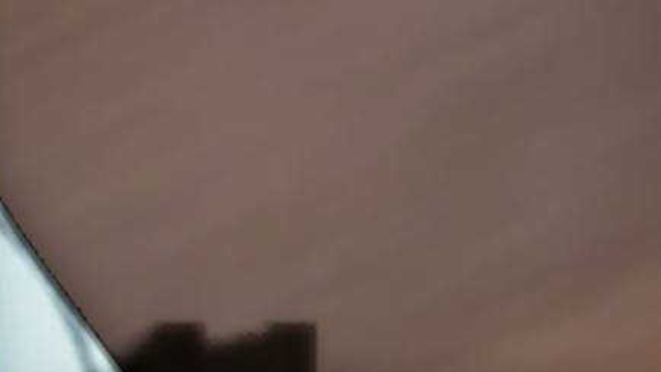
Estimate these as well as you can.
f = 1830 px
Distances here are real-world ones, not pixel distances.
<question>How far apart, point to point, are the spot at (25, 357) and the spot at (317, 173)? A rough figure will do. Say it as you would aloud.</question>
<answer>One inch.</answer>
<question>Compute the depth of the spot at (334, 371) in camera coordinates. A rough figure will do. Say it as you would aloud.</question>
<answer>Six inches.</answer>
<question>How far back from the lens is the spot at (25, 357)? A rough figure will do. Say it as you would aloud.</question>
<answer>Six inches.</answer>
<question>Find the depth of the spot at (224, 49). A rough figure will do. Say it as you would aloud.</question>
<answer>Five inches.</answer>
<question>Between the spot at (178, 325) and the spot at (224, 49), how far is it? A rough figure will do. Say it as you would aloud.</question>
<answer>One inch.</answer>
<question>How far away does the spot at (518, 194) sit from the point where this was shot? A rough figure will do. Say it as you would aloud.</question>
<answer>Six inches.</answer>
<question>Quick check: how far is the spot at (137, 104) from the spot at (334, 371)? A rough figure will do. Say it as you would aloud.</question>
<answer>One inch.</answer>
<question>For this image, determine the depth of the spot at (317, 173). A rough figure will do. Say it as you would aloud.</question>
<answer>Six inches.</answer>
